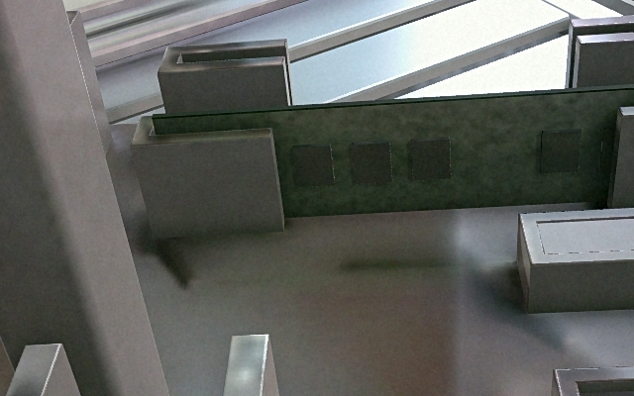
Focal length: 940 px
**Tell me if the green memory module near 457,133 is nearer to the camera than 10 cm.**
nope

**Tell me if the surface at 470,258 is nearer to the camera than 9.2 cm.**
nope

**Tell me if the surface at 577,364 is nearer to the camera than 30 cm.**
yep

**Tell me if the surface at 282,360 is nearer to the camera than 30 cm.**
yep

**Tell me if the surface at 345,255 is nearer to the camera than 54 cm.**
yep

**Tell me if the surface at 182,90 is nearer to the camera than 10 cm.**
nope

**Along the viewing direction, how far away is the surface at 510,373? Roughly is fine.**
about 19 cm

